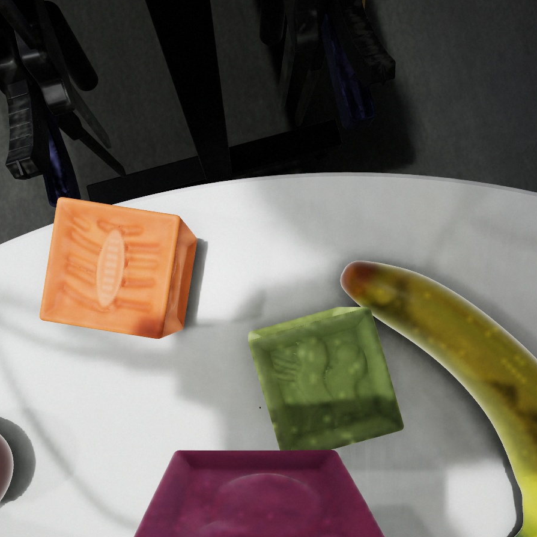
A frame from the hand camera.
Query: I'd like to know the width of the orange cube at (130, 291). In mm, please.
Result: 73 millimetres
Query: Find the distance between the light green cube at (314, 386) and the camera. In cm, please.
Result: 15.8 centimetres
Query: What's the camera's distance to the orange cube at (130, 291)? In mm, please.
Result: 162 millimetres
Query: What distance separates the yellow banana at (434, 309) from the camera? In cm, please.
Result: 17.8 centimetres
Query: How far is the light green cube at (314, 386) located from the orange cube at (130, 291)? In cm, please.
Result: 8.9 centimetres
